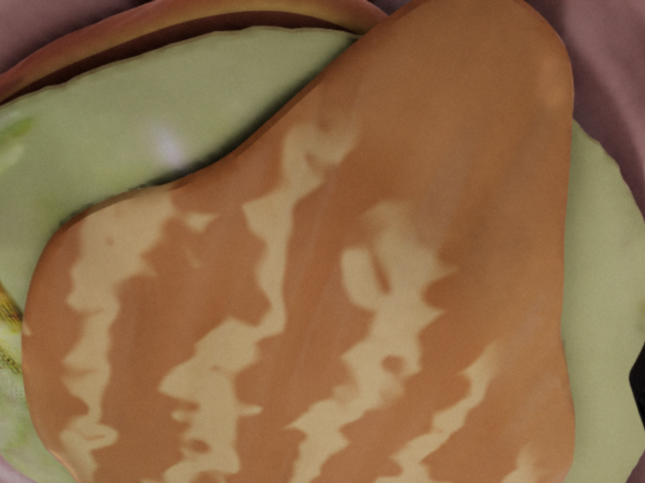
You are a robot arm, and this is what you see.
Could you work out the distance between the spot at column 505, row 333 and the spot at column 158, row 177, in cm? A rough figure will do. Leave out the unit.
7
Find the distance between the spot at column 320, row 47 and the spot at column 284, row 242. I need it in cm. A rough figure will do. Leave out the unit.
3
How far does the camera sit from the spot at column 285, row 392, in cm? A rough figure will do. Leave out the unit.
12
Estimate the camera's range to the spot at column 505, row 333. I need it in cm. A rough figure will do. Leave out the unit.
12
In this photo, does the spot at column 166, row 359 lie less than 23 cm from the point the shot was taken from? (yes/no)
Yes
